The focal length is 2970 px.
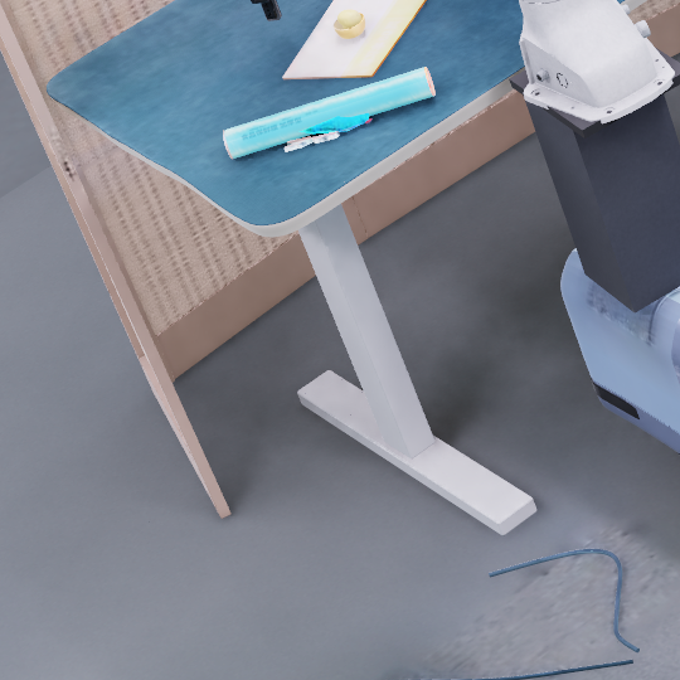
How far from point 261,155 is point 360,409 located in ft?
2.612

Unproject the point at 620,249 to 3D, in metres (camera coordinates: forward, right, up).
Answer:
(4.070, 0.385, 0.124)

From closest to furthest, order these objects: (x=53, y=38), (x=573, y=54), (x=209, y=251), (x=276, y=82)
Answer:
(x=573, y=54) → (x=276, y=82) → (x=53, y=38) → (x=209, y=251)

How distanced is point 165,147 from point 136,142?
5.9 centimetres

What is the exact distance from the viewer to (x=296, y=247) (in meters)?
5.171

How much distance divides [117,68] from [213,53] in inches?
6.27

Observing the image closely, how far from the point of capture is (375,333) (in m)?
4.526

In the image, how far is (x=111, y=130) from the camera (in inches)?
169.62

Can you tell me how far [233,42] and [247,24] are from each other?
4.6 centimetres

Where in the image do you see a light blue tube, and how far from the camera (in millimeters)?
(309, 122), 4084 millimeters

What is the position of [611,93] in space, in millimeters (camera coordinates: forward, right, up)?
(3882, 355, 322)

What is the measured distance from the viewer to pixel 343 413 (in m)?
4.810

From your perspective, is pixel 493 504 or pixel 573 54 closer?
pixel 573 54

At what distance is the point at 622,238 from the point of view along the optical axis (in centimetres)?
406.4

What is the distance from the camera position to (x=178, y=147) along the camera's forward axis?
13.791 feet

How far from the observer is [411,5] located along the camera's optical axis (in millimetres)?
4304

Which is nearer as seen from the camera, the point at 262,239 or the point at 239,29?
the point at 239,29

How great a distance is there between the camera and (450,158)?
17.335 ft
